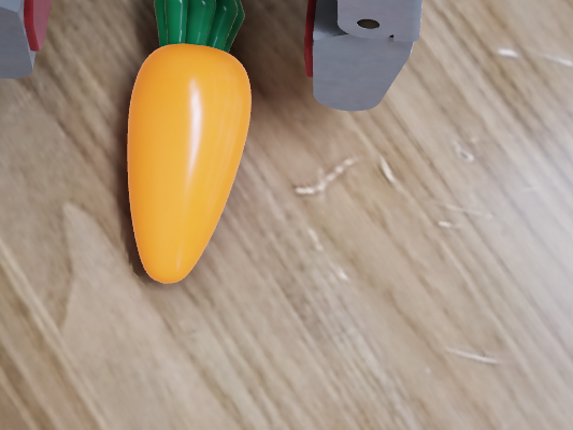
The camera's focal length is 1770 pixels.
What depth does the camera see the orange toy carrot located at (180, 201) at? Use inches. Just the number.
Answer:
20.6
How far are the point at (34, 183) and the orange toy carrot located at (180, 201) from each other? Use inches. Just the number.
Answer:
2.3
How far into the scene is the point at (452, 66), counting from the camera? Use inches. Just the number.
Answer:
21.9
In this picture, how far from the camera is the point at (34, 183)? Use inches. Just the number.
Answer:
22.0
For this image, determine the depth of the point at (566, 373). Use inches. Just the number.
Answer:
20.9
